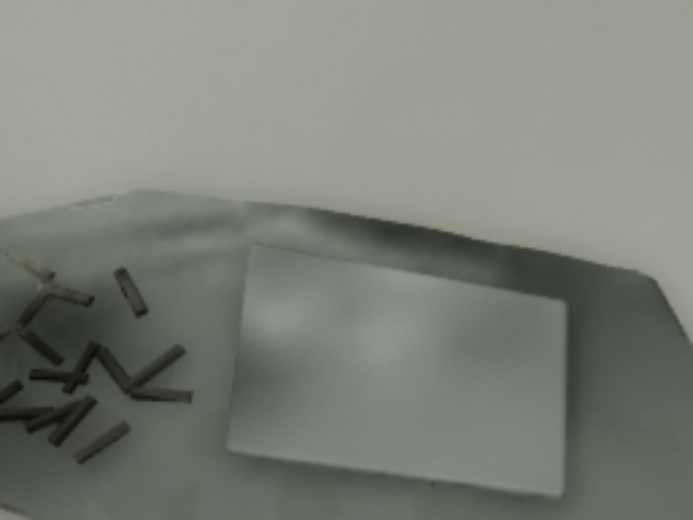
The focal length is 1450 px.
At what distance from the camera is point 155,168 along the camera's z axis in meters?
0.438

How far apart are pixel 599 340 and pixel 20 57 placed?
0.211 metres

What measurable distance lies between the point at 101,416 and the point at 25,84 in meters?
0.131

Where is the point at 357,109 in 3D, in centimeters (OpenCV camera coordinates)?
(0.3, -4.5, 44.1)

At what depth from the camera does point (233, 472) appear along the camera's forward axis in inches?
14.70

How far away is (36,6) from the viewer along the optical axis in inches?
19.02

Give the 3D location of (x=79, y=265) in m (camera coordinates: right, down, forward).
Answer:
(-0.077, 0.001, 0.417)

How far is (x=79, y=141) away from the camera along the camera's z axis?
44.7 cm

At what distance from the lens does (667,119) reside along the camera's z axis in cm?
42.5

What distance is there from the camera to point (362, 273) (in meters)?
0.398

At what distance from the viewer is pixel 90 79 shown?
1.514 feet

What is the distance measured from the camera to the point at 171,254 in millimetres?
414

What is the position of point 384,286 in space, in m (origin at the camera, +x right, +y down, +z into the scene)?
(0.010, 0.007, 0.395)

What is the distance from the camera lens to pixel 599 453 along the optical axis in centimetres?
36.4
